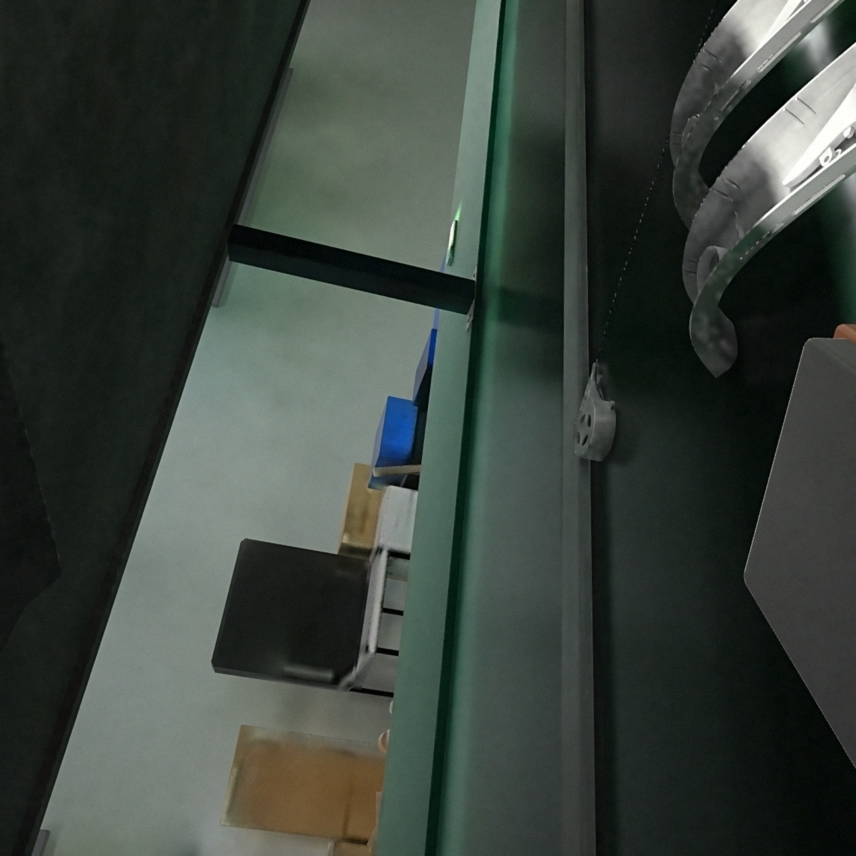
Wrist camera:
Quick check: fingertips to the spot at <632, 709>, along the approach axis, how far?
a: 57 centimeters
b: 26 centimeters
Answer: b
left or right to line up w/ the spot at <789, 192>?
a: left
b: right
Answer: b
Find: distance between gripper tips and the spot at <619, 708>.
a: 15 centimeters
b: 26 centimeters
c: 44 centimeters
d: 9 centimeters
Answer: c
